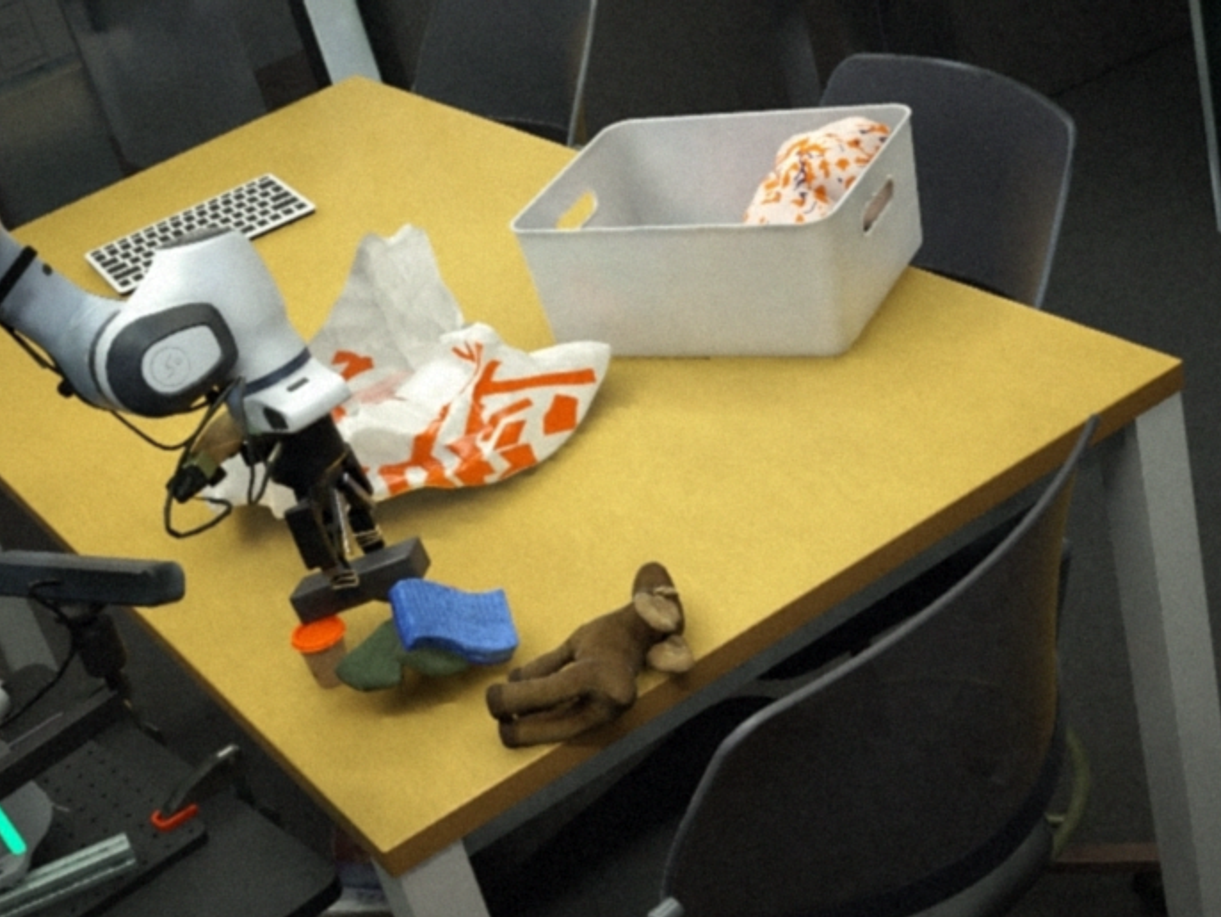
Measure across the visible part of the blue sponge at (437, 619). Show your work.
Real span: about 11.5 cm
Opposite edges: (391, 613), (515, 630)
Apparent span = sqrt((515 - 391)^2 + (630 - 613)^2) = 125 px
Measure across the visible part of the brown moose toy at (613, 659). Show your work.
Real span: about 19.5 cm
Opposite edges: (504, 745), (682, 605)
Apparent span = sqrt((682 - 504)^2 + (745 - 605)^2) = 226 px
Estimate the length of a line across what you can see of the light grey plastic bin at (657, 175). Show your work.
Real span: about 44.8 cm
Opposite edges: (521, 250), (919, 227)
Apparent span = sqrt((919 - 521)^2 + (250 - 227)^2) = 399 px
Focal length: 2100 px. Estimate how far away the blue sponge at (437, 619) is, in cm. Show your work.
Depth = focal length * real span / apparent span = 2100 * 11.5 / 125 = 193.2 cm
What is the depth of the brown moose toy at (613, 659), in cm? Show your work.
Depth = focal length * real span / apparent span = 2100 * 19.5 / 226 = 181.2 cm
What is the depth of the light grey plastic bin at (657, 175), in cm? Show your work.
Depth = focal length * real span / apparent span = 2100 * 44.8 / 399 = 235.8 cm
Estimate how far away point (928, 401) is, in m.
2.106
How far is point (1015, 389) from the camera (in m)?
2.083
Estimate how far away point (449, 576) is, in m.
2.054
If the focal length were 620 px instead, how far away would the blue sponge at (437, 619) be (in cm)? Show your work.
Depth = focal length * real span / apparent span = 620 * 11.5 / 125 = 57.0 cm
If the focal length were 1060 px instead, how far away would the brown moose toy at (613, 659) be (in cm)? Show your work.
Depth = focal length * real span / apparent span = 1060 * 19.5 / 226 = 91.5 cm
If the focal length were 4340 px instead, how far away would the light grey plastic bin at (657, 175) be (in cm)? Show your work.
Depth = focal length * real span / apparent span = 4340 * 44.8 / 399 = 487.3 cm
